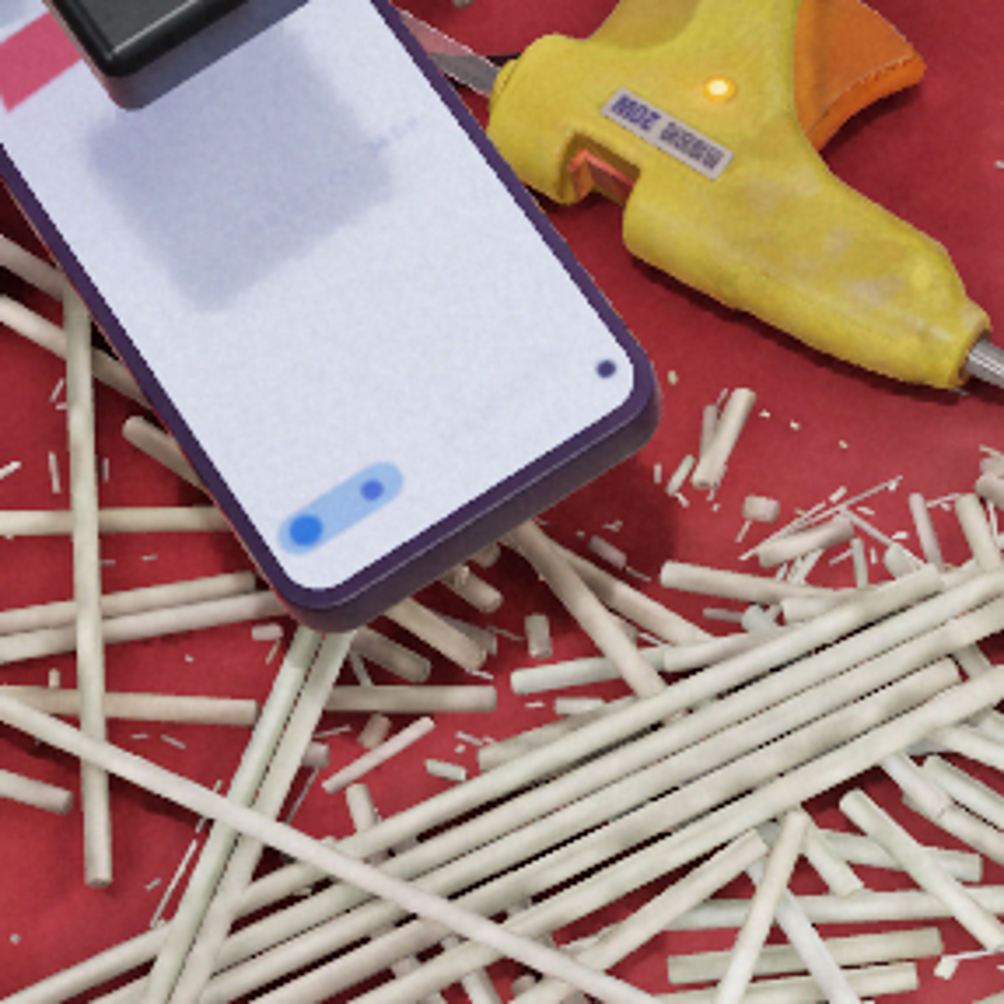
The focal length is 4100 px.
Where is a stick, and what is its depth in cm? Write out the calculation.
Location: (746, 400)
Edge pixels: (698, 489), (748, 389)
Apparent size = √((748 − 698)² + (489 − 389)²) = 112 px
True size ≈ 2.2 cm
Distance = focal length × true size / apparent size = 4100 × 2.2 / 112 = 80.5 cm
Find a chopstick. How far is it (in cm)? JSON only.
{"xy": [753, 809], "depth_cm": 74.8}
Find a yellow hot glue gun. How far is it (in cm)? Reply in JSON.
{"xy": [785, 250], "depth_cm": 78.2}
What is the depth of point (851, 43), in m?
0.808
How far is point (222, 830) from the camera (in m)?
0.756
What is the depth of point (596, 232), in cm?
81.6
